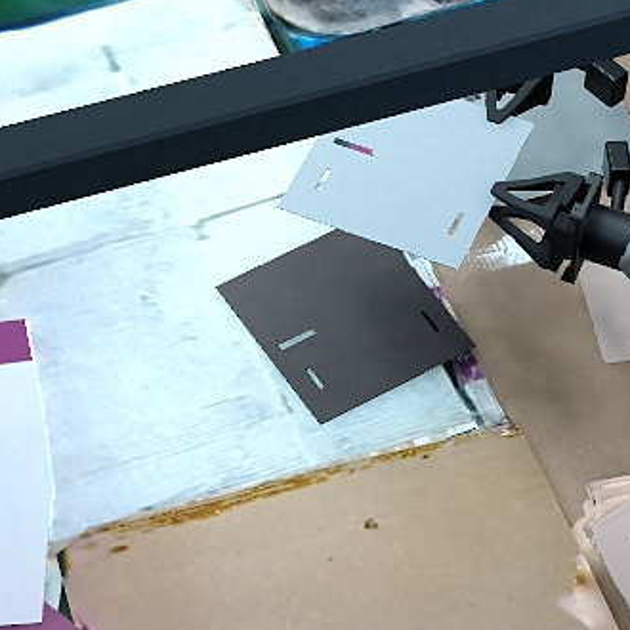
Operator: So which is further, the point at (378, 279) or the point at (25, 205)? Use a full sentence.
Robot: Between the point at (378, 279) and the point at (25, 205), the one lying at greater depth is the point at (378, 279).
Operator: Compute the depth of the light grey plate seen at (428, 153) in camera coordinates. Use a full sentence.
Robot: The light grey plate seen at (428, 153) sits 2.66 metres from the camera.
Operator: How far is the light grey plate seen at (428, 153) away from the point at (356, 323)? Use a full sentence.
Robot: The light grey plate seen at (428, 153) and the point at (356, 323) are 0.22 metres apart.
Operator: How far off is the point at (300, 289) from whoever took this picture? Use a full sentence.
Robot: The depth of the point at (300, 289) is 2.80 metres.
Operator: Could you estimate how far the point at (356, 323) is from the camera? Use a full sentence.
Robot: In this image, the depth of the point at (356, 323) is roughly 2.77 metres.
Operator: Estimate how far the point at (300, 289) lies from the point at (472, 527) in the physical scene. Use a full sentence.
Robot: The 3D distance between the point at (472, 527) and the point at (300, 289) comes to 0.35 metres.
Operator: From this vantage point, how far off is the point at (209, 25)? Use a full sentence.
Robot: The estimated depth of the point at (209, 25) from the camera is 3.04 metres.
